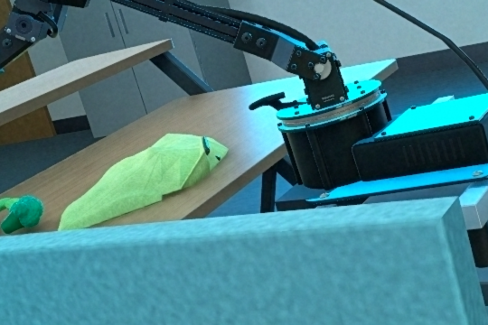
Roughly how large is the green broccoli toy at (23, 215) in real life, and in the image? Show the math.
Actual size ≈ 4.4 cm
Edge pixels: (15, 231), (34, 197)
Size in pixels = √((34 - 15)² + (231 - 197)²) = 39 px
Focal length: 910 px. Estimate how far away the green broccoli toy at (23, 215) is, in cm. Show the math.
Distance from the camera = focal length · actual size / size in pixels = 910 · 4.4 / 39 = 102.7 cm
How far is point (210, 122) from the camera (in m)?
1.348
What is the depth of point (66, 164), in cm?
135.2
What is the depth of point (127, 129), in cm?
148.6
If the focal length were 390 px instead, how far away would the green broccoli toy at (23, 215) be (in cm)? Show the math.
Distance from the camera = focal length · actual size / size in pixels = 390 · 4.4 / 39 = 44.0 cm
